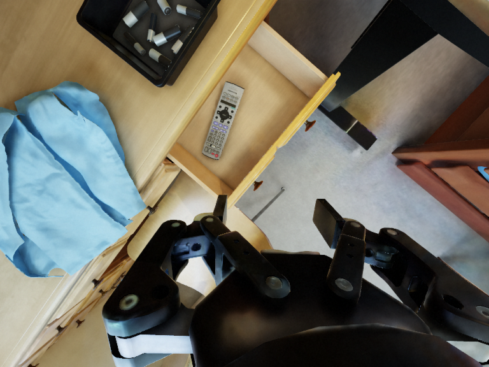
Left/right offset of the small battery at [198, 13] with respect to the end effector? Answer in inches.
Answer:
3.7 inches to the left.
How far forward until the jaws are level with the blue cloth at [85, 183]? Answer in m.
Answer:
About 0.214 meters.
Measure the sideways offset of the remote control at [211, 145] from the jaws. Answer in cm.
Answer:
10.5 centimeters to the left.
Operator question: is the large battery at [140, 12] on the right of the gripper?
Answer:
No.
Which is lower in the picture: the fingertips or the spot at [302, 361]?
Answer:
The spot at [302, 361].
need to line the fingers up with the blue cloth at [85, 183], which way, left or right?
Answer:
Left.
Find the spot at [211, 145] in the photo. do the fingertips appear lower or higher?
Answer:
Lower.
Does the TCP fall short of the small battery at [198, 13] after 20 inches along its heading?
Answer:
No.
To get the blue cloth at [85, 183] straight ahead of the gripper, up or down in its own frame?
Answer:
Down.
